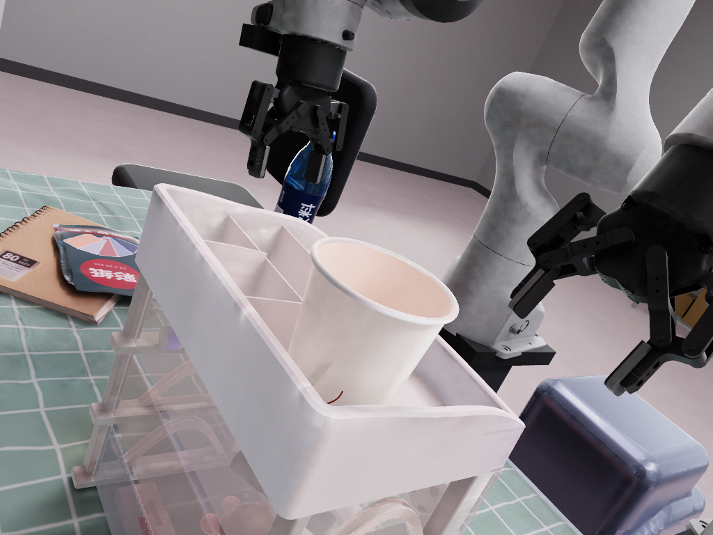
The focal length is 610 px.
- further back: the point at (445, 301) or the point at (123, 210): the point at (123, 210)
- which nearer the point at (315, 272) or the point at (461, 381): the point at (315, 272)
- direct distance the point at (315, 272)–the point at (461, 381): 14.8 cm
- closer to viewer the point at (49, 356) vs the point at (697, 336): the point at (697, 336)
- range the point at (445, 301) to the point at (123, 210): 72.7 cm
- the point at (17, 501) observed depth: 42.3 cm
